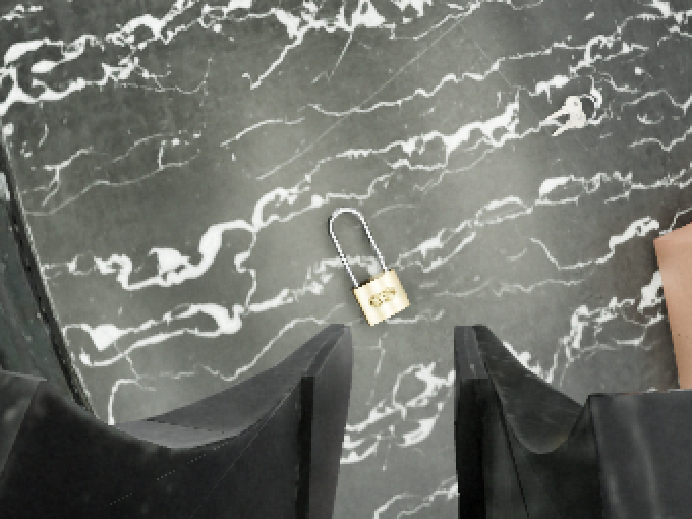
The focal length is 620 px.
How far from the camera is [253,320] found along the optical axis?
0.381 meters

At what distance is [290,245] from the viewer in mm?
382

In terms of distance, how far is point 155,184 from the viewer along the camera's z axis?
0.360 metres

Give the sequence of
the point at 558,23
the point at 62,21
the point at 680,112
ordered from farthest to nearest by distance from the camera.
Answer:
the point at 680,112 > the point at 558,23 > the point at 62,21

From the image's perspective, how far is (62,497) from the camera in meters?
0.039

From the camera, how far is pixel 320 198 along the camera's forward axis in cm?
38.3

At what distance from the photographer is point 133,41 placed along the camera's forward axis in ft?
1.139

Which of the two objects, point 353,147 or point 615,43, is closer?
point 353,147

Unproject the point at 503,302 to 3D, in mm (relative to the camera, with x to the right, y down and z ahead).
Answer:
(108, 30, 418)

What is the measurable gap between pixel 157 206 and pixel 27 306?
0.104 metres

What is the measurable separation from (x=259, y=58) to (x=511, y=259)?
21.4 centimetres

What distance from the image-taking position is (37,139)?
0.340 metres

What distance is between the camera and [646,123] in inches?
17.05

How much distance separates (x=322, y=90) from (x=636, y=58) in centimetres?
24.8

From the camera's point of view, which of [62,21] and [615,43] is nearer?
[62,21]

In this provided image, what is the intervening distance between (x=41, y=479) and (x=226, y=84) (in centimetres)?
35.1

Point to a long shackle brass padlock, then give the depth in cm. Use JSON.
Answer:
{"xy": [367, 294], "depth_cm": 38.4}

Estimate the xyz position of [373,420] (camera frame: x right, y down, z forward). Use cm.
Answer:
(1.6, 10.6, 40.5)
